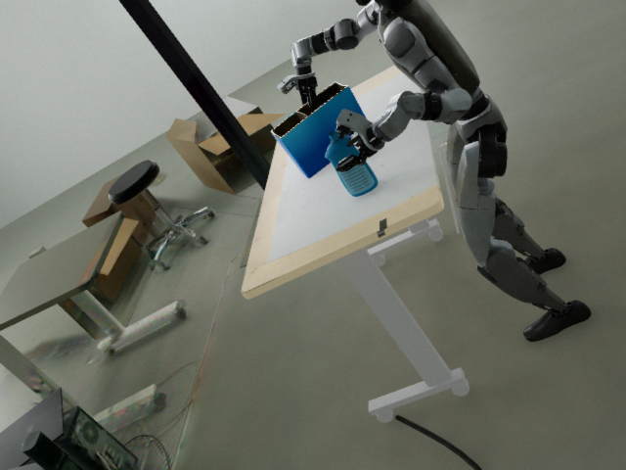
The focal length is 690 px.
The estimated distance from the surface at (314, 174) to the surface at (478, 104) is 56 cm.
The estimated distance from the surface at (479, 121) to the surface at (417, 98) is 34 cm.
The estimated distance from the surface at (339, 106) to the surface at (332, 40) is 20 cm.
